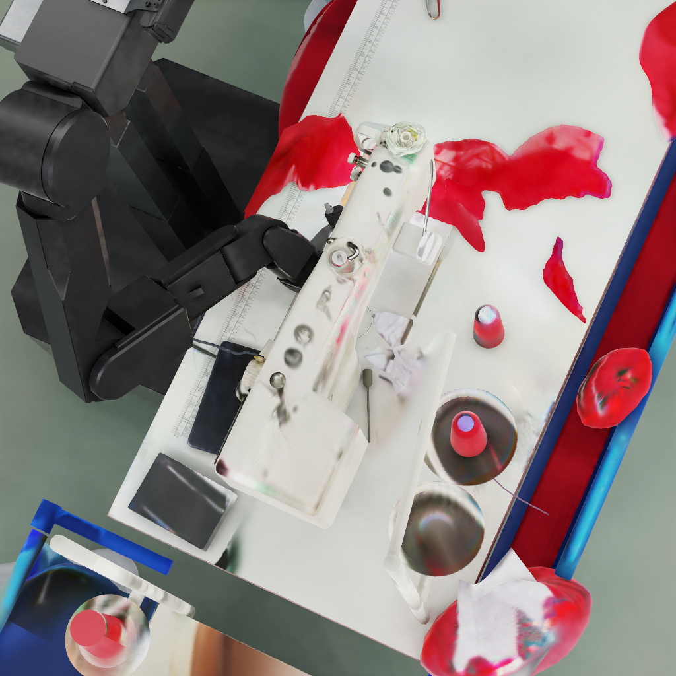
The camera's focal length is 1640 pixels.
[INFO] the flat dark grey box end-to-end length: 0.13 m
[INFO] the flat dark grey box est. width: 0.09 m
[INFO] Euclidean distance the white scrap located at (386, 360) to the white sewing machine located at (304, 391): 0.25 m
